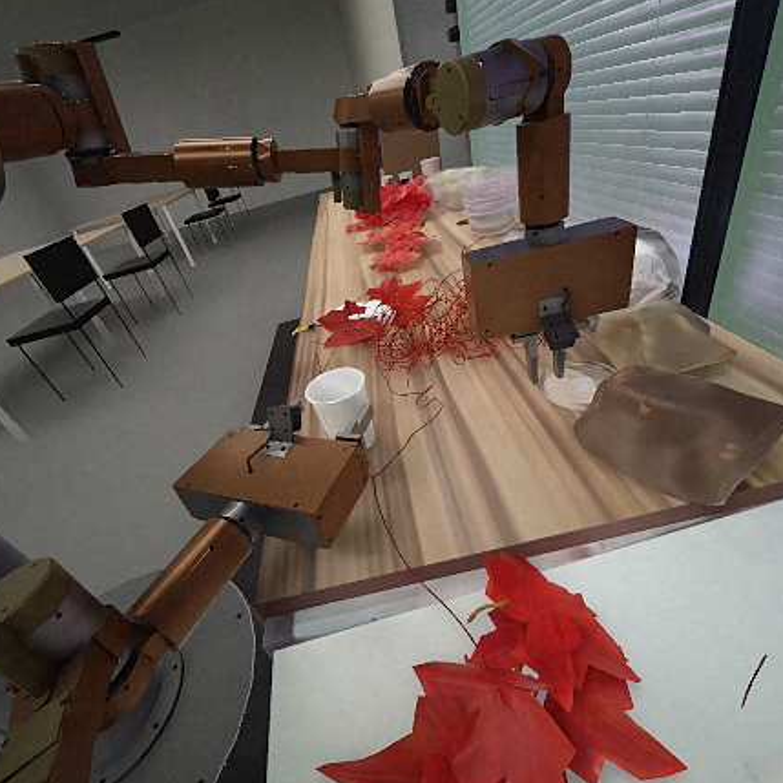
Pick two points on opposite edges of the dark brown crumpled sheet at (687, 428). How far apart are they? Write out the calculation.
Physical size: about 11.1 cm
Edges: (676, 498), (696, 376)
Apparent size = sqrt((696 - 676)^2 + (498 - 376)^2) = 124 px
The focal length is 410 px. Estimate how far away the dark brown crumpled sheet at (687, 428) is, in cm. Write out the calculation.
Distance from the camera = focal length * physical size / apparent size = 410 * 11.1 / 124 = 36.7 cm
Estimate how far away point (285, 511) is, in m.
0.322
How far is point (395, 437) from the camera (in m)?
0.509
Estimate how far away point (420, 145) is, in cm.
183.8
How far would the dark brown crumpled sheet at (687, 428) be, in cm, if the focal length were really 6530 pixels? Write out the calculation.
Distance from the camera = focal length * physical size / apparent size = 6530 * 11.1 / 124 = 584.5 cm
